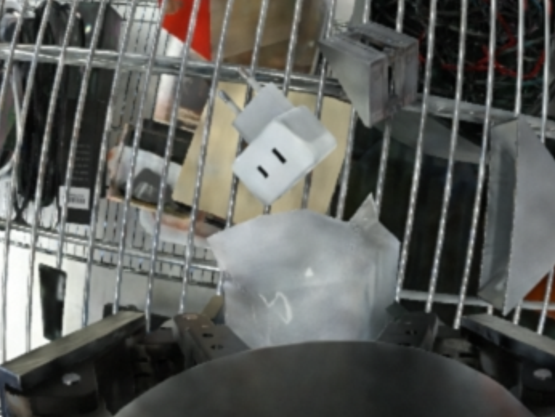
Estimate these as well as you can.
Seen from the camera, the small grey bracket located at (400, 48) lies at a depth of 22.9 cm.
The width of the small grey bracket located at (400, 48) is 4.8 cm.
